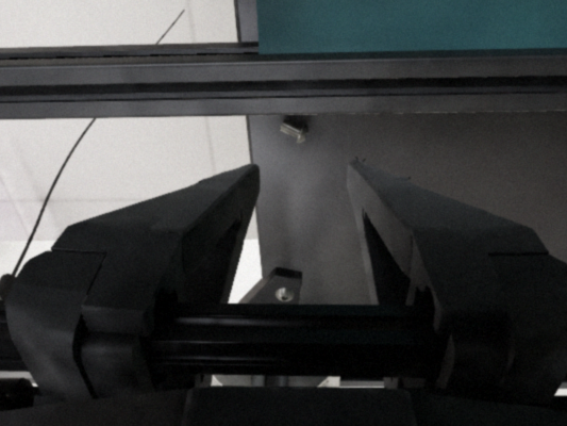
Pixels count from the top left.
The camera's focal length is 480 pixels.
Question: Now find how far pixel x=209, y=207 is from pixel x=103, y=362. [centimetres] Leave out the unit.
Answer: 4.3

Question: What's the 3D distance pixel x=281, y=49 to pixel x=396, y=79? [centimetres] Leave out the unit.
Answer: 4.1

Question: How far is pixel x=103, y=362 from where the picture was taken? [centimetres] Leave out the unit.
Answer: 8.4

Question: Between pixel x=295, y=354 and pixel x=400, y=76, what's closest to the camera?
Answer: pixel x=295, y=354

Question: checking depth order, pixel x=444, y=375 or pixel x=396, y=79 nearer the camera?
Answer: pixel x=444, y=375

Question: Ranking pixel x=209, y=207 and pixel x=281, y=49 by distance from the camera, which comes out farther?
Answer: pixel x=281, y=49

